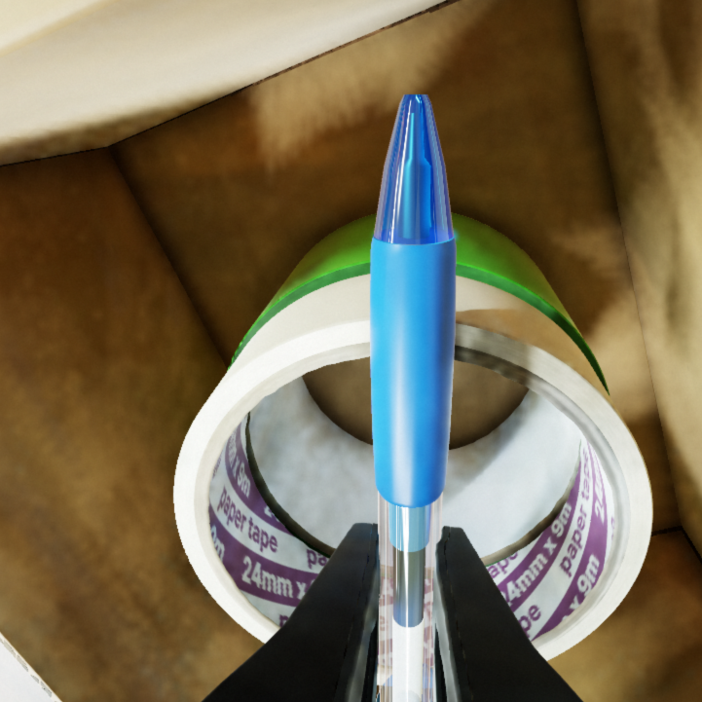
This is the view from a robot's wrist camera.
Centering the tool tip on the white tape roll at pixel (593, 579) calls for a sideways translation of 0.04 metres to the right.
